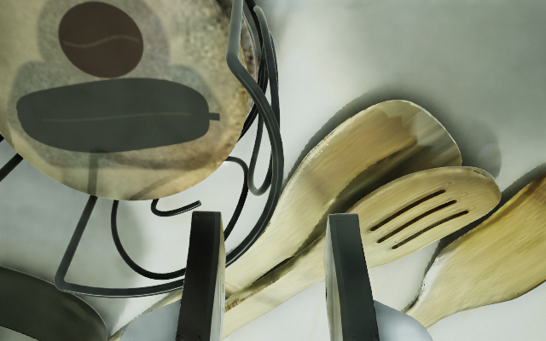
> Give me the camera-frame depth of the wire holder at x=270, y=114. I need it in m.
About 0.14 m from the camera.
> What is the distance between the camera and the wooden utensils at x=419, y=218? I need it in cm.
Its depth is about 25 cm.
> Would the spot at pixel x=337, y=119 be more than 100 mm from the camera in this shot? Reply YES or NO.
YES
